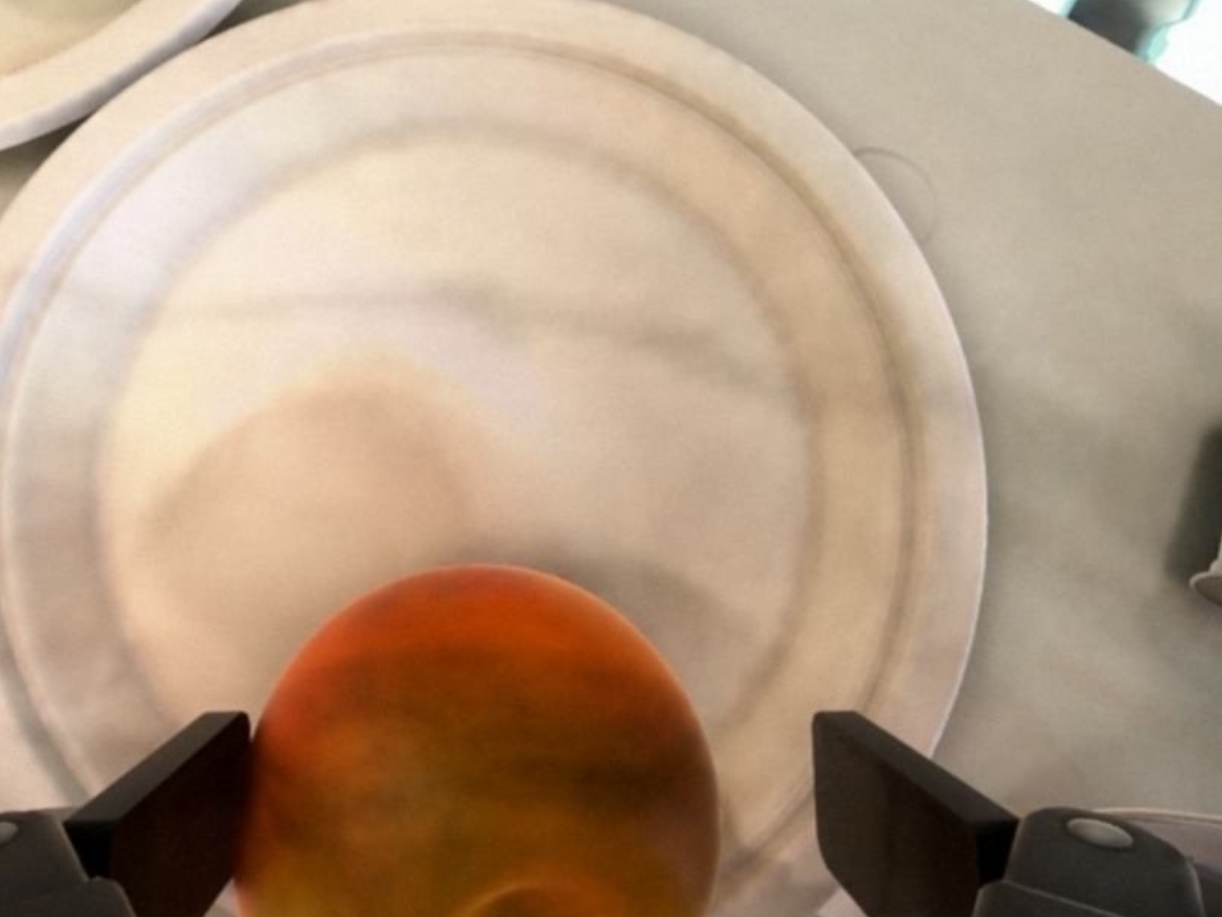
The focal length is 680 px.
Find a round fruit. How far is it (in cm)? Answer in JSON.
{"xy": [481, 777], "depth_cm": 8.1}
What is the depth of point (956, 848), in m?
0.071
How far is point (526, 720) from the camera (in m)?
0.084
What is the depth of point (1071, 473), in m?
0.165
